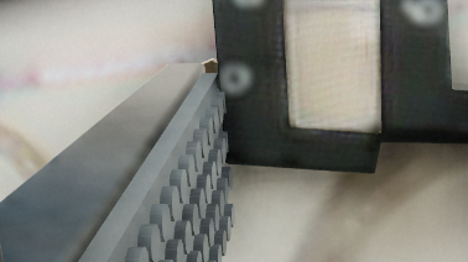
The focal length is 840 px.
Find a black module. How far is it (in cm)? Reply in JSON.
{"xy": [306, 88], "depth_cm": 10.2}
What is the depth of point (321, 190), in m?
0.124
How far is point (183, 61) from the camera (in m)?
0.118
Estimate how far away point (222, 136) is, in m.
0.104
